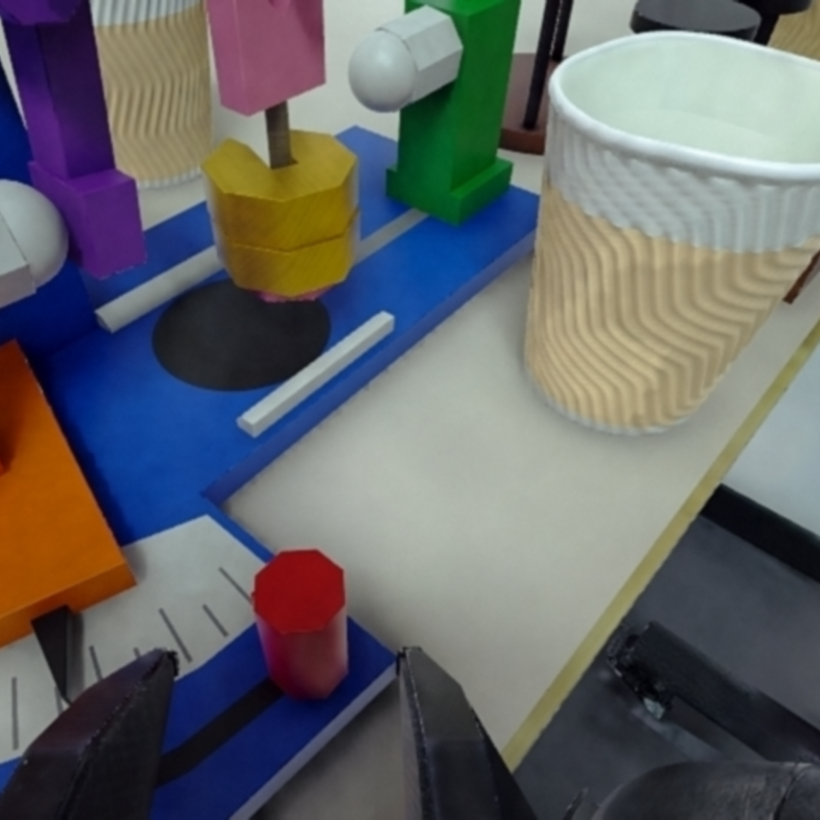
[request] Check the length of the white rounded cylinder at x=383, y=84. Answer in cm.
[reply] The actual length of the white rounded cylinder at x=383, y=84 is close to 3.6 centimeters.
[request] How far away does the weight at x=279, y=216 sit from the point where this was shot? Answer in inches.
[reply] Measured from the camera, the weight at x=279, y=216 is 6.0 inches away.
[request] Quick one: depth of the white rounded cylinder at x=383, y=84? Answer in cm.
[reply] The white rounded cylinder at x=383, y=84 has a depth from the camera of 18.5 centimeters.
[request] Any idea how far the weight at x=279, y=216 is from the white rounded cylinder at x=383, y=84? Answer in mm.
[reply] Taking depth into account, the weight at x=279, y=216 and the white rounded cylinder at x=383, y=84 are 63 millimeters apart.
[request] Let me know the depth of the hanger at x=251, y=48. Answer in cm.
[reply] In this image, the depth of the hanger at x=251, y=48 is roughly 13.3 centimeters.
